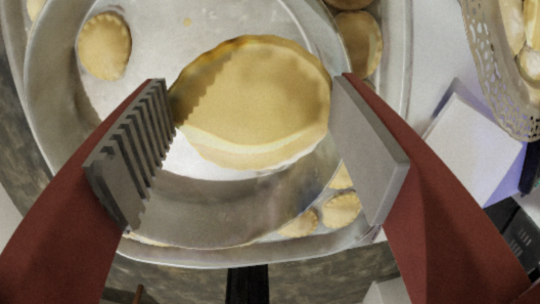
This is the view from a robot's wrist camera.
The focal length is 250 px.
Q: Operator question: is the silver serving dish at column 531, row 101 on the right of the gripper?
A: yep
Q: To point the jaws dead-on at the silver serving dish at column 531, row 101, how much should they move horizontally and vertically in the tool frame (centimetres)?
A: right by 21.2cm / down by 1.2cm
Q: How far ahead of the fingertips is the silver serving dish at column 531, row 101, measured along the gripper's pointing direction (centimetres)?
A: 2.9cm
